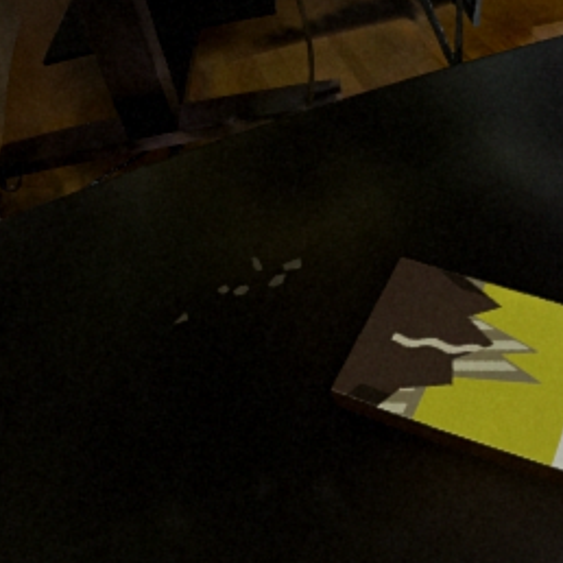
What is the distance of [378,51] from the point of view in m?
1.290

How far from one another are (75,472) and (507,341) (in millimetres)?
247

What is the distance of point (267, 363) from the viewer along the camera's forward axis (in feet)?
1.268

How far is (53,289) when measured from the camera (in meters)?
0.453

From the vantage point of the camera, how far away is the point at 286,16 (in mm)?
1429

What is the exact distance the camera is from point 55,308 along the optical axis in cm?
44.2

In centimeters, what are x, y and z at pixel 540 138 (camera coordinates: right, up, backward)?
(18.0, 10.0, -44.8)

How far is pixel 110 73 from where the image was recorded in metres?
1.004

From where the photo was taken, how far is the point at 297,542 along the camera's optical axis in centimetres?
32.2

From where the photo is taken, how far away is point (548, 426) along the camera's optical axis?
1.012 feet

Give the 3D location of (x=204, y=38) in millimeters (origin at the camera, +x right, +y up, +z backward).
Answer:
(-181, 526, -1436)

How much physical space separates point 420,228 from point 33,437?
0.884ft

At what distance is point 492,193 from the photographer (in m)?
0.427

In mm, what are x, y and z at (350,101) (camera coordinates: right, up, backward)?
(51, 137, -509)
